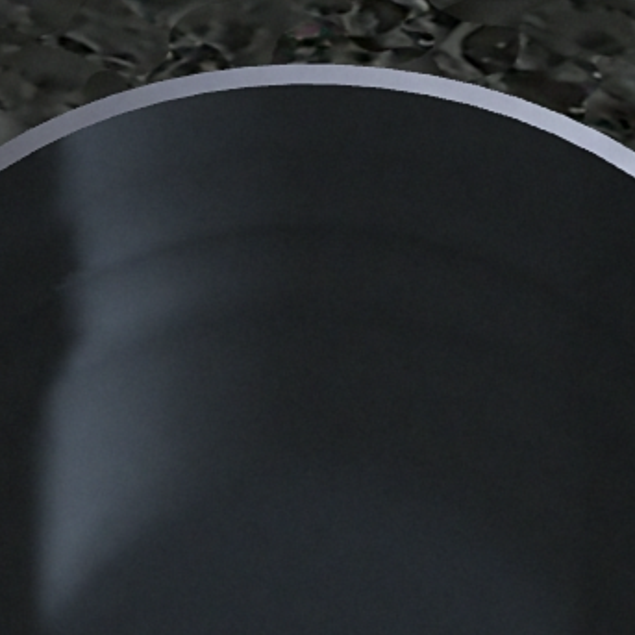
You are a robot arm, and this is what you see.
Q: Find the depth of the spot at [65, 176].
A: 4.1 inches
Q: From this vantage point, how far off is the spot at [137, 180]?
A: 4.3 inches
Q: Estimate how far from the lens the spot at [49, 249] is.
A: 4.2 inches
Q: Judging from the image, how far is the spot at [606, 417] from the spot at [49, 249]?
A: 1.9 inches
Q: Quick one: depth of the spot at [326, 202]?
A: 4.5 inches
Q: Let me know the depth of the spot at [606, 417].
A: 4.6 inches
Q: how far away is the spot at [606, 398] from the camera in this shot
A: 4.5 inches
